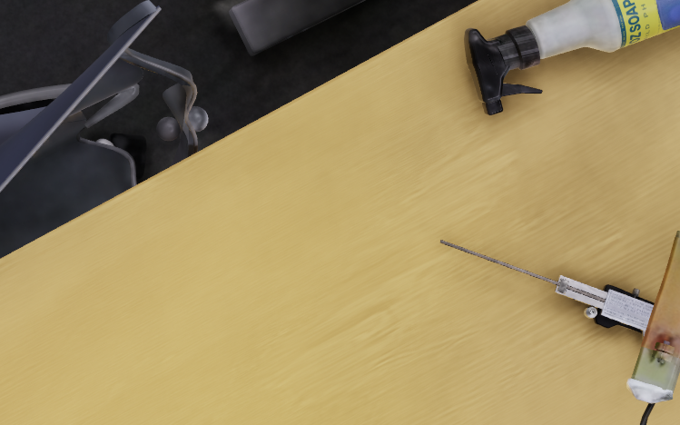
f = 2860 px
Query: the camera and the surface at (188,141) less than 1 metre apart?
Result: no
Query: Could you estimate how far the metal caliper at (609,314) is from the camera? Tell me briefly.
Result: The metal caliper at (609,314) sits about 2.57 metres away.
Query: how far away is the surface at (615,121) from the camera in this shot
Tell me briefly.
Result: Maybe 2.61 metres.
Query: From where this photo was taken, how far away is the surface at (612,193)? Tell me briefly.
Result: Its depth is about 2.60 metres.
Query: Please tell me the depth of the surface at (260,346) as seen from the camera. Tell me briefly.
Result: Maybe 2.54 metres.
